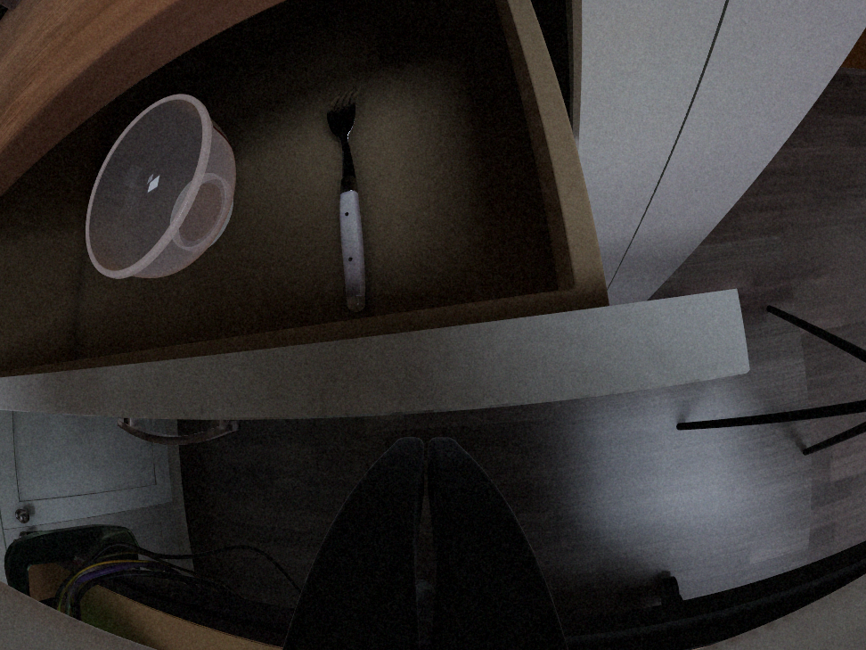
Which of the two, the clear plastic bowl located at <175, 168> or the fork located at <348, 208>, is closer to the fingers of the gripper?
The fork.

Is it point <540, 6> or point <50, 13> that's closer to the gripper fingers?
Point <540, 6>.

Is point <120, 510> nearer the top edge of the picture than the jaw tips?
No.

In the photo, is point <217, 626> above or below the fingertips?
Below.

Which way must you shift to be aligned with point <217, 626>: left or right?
Left.

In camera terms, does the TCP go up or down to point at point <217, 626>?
Down.

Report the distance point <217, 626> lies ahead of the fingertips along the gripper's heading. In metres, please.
0.071 m.

